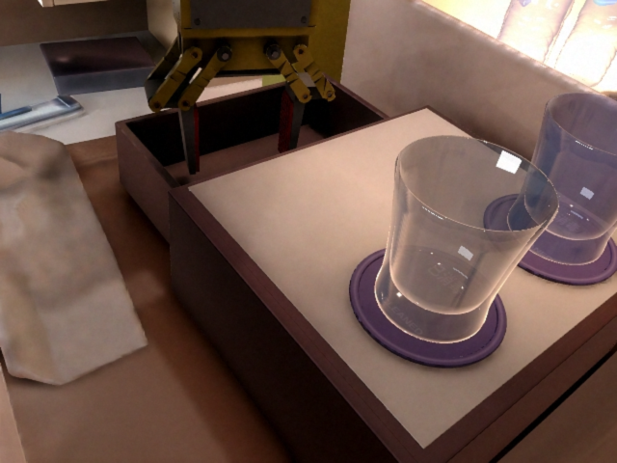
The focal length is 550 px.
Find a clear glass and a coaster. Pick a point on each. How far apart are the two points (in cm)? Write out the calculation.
Clear glass: pixel (441, 275), depth ≈ 25.4 cm
Coaster: pixel (410, 350), depth ≈ 28.1 cm
Offset across the image ≈ 4.1 cm
Depth offset = 28.1 - 25.4 = 2.7 cm
Total distance = sqrt(offset across the image^2 + depth offset^2) = sqrt(4.1^2 + 2.7^2) = 4.9 cm
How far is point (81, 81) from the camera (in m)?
1.982
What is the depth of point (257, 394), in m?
0.346
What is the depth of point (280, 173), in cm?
38.8
